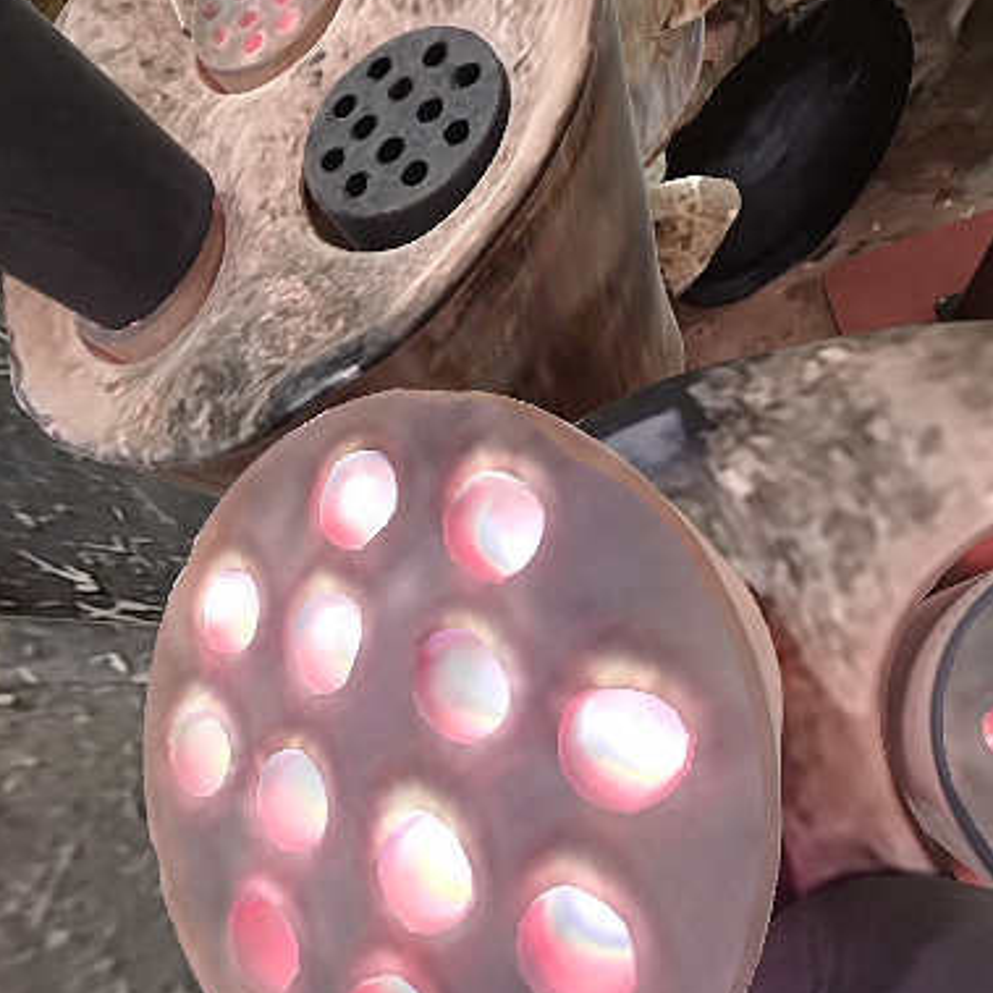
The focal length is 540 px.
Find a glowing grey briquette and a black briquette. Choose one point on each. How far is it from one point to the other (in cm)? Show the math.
Glowing grey briquette: at (289, 1), depth ≈ 29.3 cm
Black briquette: at (444, 95), depth ≈ 23.6 cm
Difference in the image plane ≈ 13.6 cm
Depth difference = 29.3 - 23.6 = 5.7 cm
Distance = √(difference in the image plane² + depth difference²) = √(13.6² + 5.7²) = 14.7 cm
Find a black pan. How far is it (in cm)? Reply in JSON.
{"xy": [831, 93], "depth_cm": 77.5}
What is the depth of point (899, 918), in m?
0.096
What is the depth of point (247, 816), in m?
0.081
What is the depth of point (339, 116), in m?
0.260
